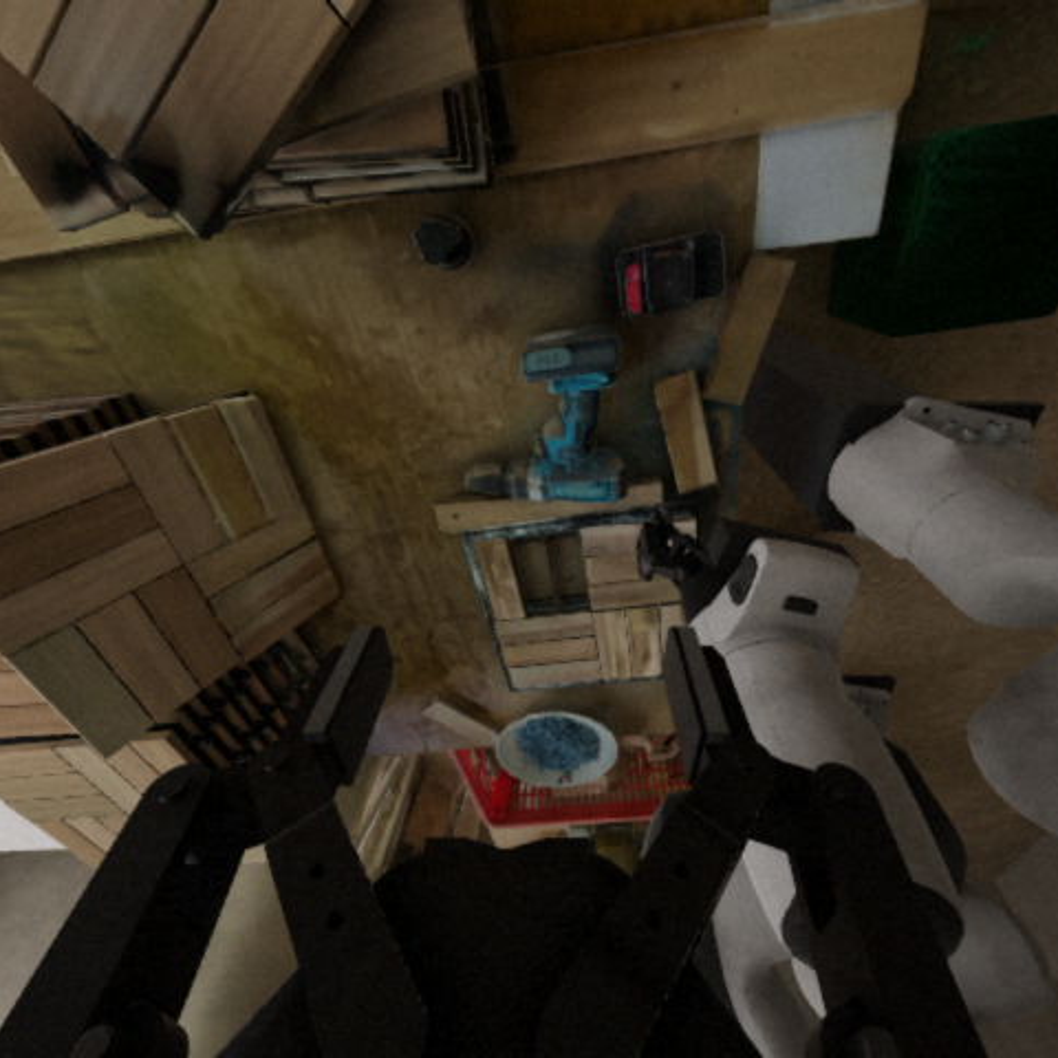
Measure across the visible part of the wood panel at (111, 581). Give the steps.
True span ≈ 29.4 cm
Opposite edges: (54, 445), (167, 714)
Span in pixels = √((167 - 54)² + (714 - 445)²) = 292 px
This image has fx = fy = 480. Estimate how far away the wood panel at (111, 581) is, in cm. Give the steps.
Distance = focal length · true span / span in pixels = 480 · 29.4 / 292 = 48.3 cm
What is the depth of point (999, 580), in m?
0.389
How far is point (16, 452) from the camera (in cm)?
43.7
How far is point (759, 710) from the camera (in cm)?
25.1
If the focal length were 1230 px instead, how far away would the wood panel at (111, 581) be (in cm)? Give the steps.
Distance = focal length · true span / span in pixels = 1230 · 29.4 / 292 = 123.8 cm
